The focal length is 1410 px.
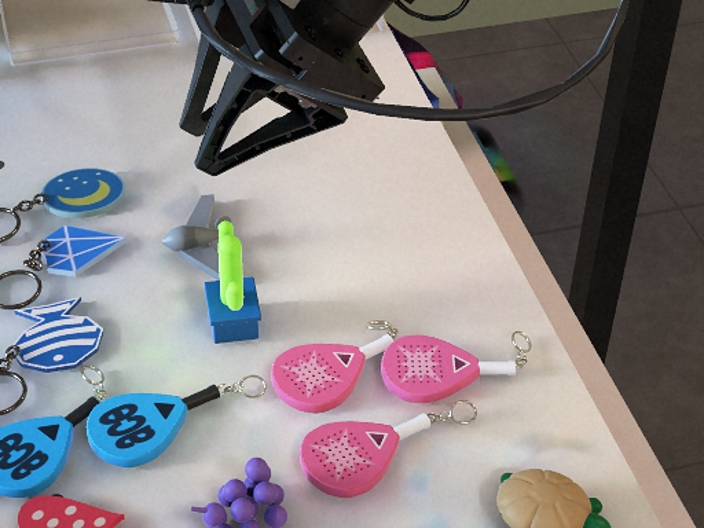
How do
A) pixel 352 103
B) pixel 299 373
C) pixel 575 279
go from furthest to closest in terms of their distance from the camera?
pixel 575 279 → pixel 299 373 → pixel 352 103

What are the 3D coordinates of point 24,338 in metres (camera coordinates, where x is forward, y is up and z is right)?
(0.746, -0.040, -0.173)

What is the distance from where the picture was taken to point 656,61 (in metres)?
1.430

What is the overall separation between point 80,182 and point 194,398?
19.1 cm

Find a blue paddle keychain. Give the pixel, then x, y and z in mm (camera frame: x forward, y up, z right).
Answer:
[128,425], at (698, -80, -110)

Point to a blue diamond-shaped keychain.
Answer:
(66,248)

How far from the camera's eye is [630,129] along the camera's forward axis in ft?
4.869

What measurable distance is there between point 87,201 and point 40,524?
9.16 inches

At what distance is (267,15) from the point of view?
0.713 m

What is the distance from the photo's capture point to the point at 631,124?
4.853 feet

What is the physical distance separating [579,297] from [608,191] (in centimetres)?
17.7

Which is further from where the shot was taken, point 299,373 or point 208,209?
point 208,209

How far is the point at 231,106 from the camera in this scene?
0.737m

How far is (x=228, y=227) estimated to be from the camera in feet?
2.417

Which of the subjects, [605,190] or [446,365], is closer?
[446,365]

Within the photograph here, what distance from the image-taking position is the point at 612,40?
639 millimetres

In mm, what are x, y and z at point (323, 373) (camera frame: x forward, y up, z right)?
(727, -56, -14)

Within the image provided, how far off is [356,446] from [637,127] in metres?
0.878

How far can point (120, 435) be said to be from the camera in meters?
0.693
